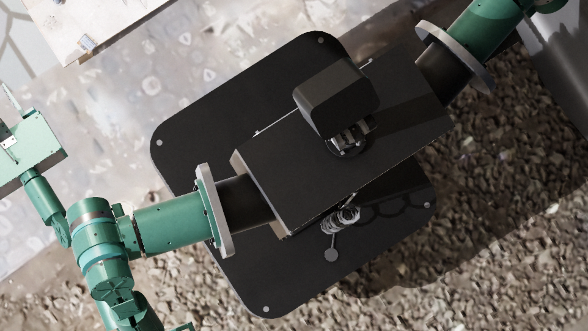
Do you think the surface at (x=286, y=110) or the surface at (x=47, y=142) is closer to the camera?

The surface at (x=47, y=142) is nearer.

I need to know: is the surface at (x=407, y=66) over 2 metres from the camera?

yes

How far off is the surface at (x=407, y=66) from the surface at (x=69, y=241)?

roughly 0.69 metres

